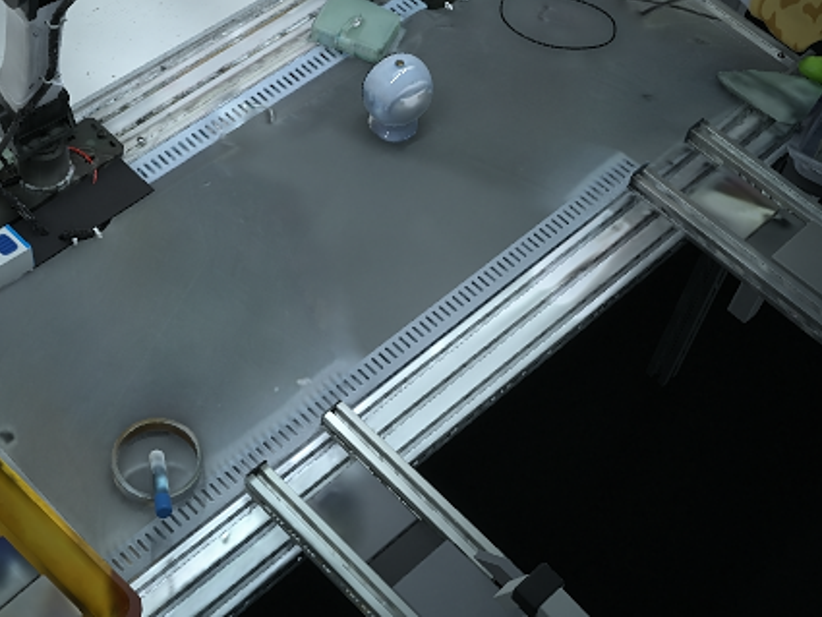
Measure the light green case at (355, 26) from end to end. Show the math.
True size ≈ 10.6 cm
Opposite edges: (319, 10), (392, 43)
Size in the image = √((392 − 319)² + (43 − 10)²) = 80 px
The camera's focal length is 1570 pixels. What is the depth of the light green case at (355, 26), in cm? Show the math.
Distance from the camera = focal length × true size ÷ size in the image = 1570 × 10.6 ÷ 80 = 208.0 cm
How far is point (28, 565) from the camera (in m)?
1.538
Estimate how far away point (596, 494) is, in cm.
254.6
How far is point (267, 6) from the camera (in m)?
2.139
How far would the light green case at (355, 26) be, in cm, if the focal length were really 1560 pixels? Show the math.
Distance from the camera = focal length × true size ÷ size in the image = 1560 × 10.6 ÷ 80 = 206.7 cm
